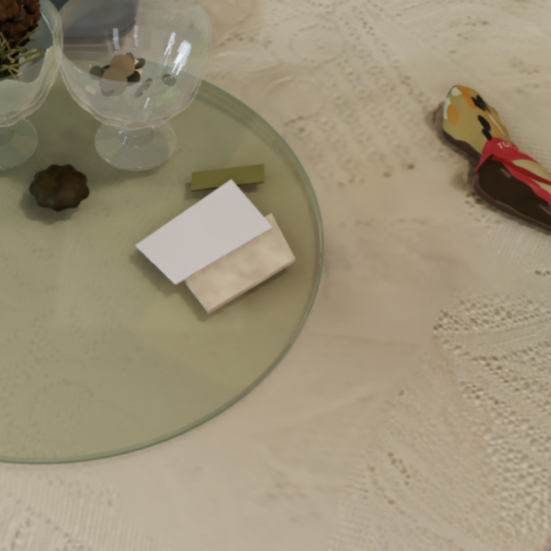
Calculate the distance from the brown seed pod at (53, 192) to the thin flat rectangular strip at (249, 176).
=> Approximately 12.9 centimeters
depth of the glass goblet at (157, 72)
=> Approximately 85.7 centimeters
How far does the camera sit from the beige rectangular slab at (218, 280)?
=> Approximately 80.2 centimeters
Depth to the snack wrapper at (482, 136), please.
=> Approximately 88.8 centimeters
Depth reading at the thin flat rectangular strip at (249, 176)?
=> Approximately 86.1 centimeters
How far off is the white card at (185, 248) from the spot at (312, 316)?
=> Approximately 8.9 centimeters
